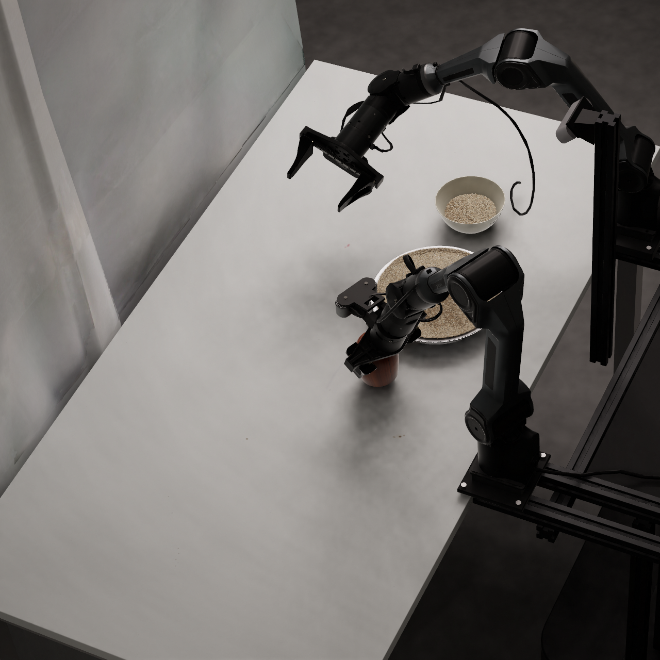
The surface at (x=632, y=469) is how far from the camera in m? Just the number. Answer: 3.18
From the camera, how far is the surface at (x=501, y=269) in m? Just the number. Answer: 2.84
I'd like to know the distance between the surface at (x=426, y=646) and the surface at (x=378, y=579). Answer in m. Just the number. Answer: 0.84
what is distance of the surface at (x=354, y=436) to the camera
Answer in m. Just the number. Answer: 3.25
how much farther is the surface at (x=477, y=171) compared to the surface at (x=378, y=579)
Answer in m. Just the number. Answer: 0.61
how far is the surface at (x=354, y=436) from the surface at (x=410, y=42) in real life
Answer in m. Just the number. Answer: 2.09
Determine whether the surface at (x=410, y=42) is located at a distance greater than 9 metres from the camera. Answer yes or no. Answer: no
